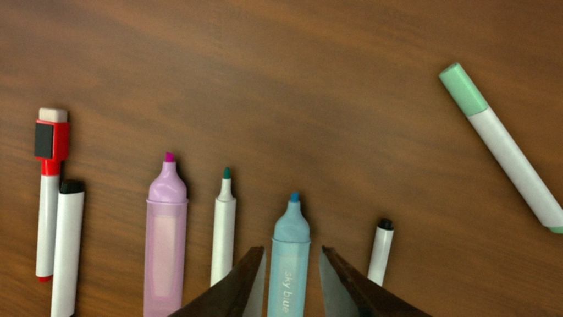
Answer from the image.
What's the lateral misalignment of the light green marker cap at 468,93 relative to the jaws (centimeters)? 10.2cm right
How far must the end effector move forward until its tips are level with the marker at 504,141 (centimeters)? 6.2cm
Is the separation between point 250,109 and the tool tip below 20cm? Yes
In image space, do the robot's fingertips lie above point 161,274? Yes
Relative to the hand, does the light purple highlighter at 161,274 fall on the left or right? Left
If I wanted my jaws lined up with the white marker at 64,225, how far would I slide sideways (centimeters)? 13.8cm left
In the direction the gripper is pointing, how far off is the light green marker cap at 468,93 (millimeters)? 77mm
